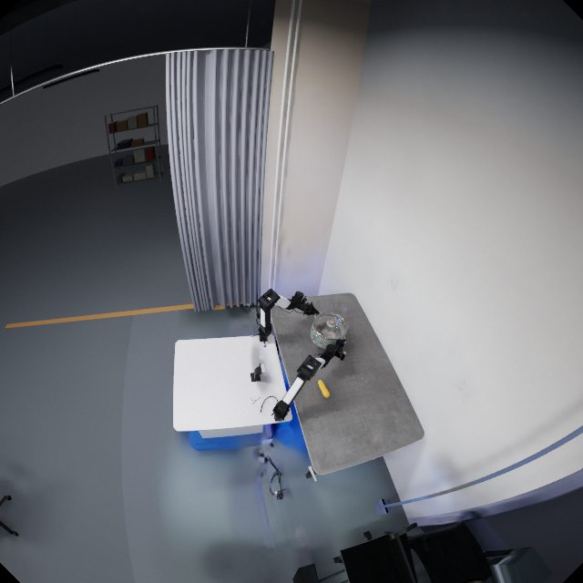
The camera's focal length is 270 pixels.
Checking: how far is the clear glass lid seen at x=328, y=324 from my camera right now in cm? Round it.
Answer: Roughly 183 centimeters from the viewpoint.
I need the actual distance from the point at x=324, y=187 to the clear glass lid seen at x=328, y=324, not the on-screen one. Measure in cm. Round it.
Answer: Somewhere around 129 centimeters.
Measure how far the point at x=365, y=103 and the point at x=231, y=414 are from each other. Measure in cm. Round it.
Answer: Approximately 238 centimeters.
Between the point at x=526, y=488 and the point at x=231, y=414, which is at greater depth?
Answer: The point at x=231, y=414 is more distant.
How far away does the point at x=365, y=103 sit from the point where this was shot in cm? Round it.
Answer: Roughly 171 centimeters from the viewpoint.
